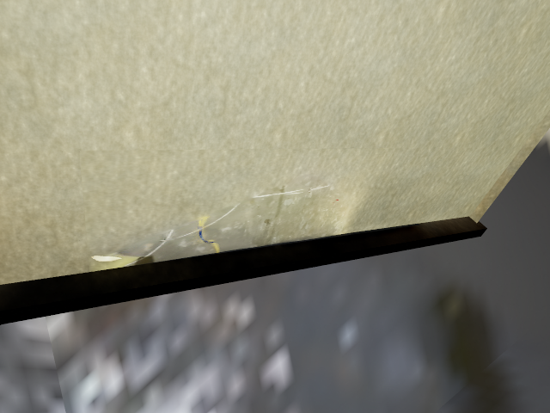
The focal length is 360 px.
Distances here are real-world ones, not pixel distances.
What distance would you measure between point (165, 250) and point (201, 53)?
973mm

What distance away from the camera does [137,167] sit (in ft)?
4.741

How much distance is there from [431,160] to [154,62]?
68.33 inches

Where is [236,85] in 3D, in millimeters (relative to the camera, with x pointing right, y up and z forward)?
(-146, 462, 1396)

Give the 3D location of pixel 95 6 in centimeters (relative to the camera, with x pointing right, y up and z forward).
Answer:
(-51.8, 57.7, 105.4)

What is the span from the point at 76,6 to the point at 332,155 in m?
1.229

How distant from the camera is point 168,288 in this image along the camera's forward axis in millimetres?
1788

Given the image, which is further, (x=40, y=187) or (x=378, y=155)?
(x=378, y=155)

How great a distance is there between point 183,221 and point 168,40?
82.3 cm

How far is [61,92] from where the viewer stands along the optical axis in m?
1.160

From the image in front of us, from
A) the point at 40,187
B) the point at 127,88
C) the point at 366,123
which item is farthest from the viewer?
the point at 366,123

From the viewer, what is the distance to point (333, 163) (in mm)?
1912

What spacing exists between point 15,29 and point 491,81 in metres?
2.168

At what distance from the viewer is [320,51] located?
145.2 cm

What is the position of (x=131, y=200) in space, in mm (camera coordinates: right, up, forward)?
(-605, 27, 1532)

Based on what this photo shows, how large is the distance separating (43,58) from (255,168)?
90.0 cm

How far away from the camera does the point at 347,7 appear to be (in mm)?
1380

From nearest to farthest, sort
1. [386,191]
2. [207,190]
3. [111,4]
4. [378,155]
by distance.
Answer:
[111,4]
[207,190]
[378,155]
[386,191]

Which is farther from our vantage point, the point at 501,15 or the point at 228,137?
the point at 501,15

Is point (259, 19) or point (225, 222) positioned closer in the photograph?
point (259, 19)

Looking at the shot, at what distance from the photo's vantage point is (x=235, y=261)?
197.2 centimetres

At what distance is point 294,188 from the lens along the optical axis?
1.906m

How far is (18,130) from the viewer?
46.45 inches
